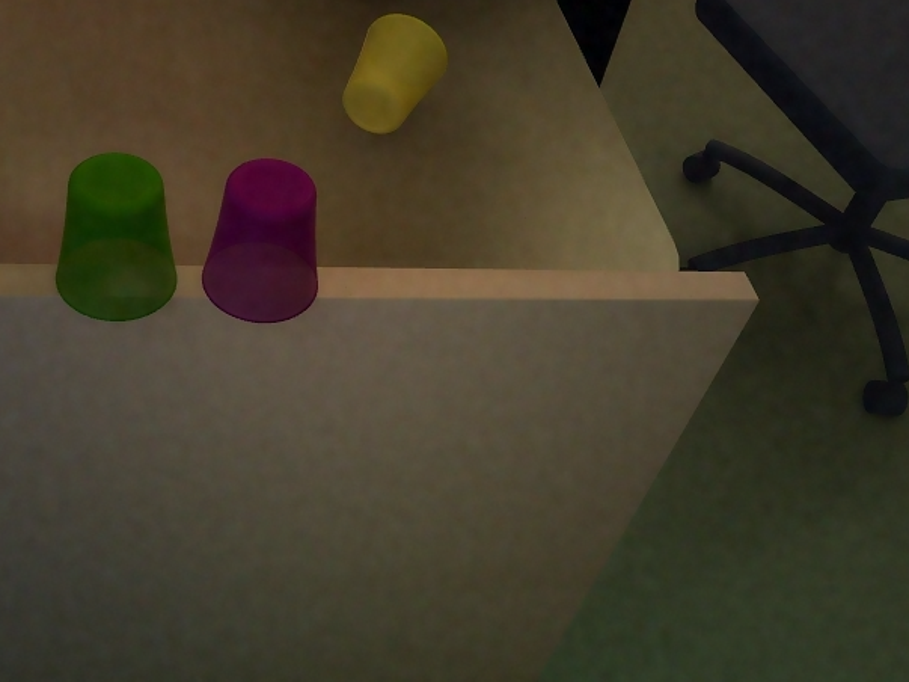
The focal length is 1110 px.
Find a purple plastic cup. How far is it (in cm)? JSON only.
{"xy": [269, 224], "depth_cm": 66.0}
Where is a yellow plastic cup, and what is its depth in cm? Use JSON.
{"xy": [391, 52], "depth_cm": 93.2}
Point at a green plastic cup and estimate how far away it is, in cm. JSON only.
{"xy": [127, 260], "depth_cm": 66.6}
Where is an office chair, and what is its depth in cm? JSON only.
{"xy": [840, 50], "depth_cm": 167.2}
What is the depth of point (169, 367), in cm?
76.5
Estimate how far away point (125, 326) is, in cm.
73.0
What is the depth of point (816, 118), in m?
1.585
